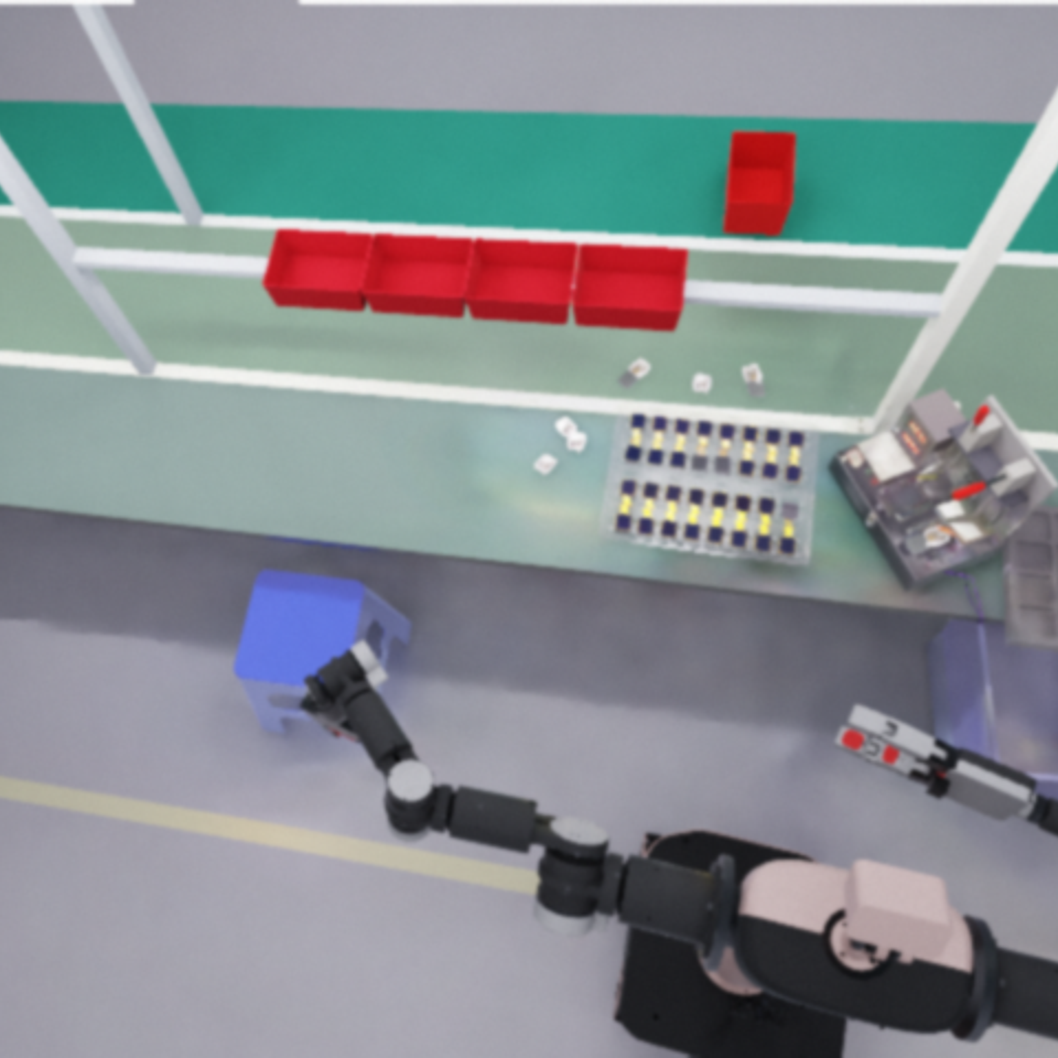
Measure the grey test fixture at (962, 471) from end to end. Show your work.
Actual size ≈ 37.1 cm
Opposite edges: (870, 535), (1019, 432)
Apparent size = sqrt((1019 - 870)^2 + (535 - 432)^2) = 181 px
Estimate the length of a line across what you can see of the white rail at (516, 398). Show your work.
Actual size ≈ 171.0 cm
Opposite edges: (154, 369), (857, 426)
Apparent size = sqrt((857 - 154)^2 + (426 - 369)^2) = 705 px
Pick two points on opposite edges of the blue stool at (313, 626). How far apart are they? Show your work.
Actual size ≈ 40.4 cm
Opposite edges: (238, 679), (368, 588)
Apparent size = sqrt((368 - 238)^2 + (679 - 588)^2) = 159 px
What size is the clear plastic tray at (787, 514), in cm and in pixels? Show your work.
Actual size ≈ 44.8 cm
Opposite edges: (608, 473), (815, 496)
Apparent size = sqrt((815 - 608)^2 + (496 - 473)^2) = 208 px
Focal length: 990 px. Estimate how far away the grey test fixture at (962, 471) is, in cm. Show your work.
Distance from the camera = focal length * actual size / apparent size = 990 * 37.1 / 181 = 202.9 cm
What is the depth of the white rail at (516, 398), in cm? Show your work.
Distance from the camera = focal length * actual size / apparent size = 990 * 171.0 / 705 = 240.1 cm
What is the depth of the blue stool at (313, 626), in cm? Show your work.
Distance from the camera = focal length * actual size / apparent size = 990 * 40.4 / 159 = 251.5 cm
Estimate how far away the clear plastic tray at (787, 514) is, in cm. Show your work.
Distance from the camera = focal length * actual size / apparent size = 990 * 44.8 / 208 = 213.2 cm
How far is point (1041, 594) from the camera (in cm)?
202.5
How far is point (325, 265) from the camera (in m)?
2.05
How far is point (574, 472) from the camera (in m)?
2.29
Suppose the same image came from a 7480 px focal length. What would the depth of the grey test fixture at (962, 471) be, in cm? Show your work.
Distance from the camera = focal length * actual size / apparent size = 7480 * 37.1 / 181 = 1533.2 cm
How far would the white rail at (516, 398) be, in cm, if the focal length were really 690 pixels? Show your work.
Distance from the camera = focal length * actual size / apparent size = 690 * 171.0 / 705 = 167.4 cm
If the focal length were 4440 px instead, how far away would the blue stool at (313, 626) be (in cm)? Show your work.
Distance from the camera = focal length * actual size / apparent size = 4440 * 40.4 / 159 = 1128.2 cm
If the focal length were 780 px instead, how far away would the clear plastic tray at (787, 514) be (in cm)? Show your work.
Distance from the camera = focal length * actual size / apparent size = 780 * 44.8 / 208 = 168.0 cm
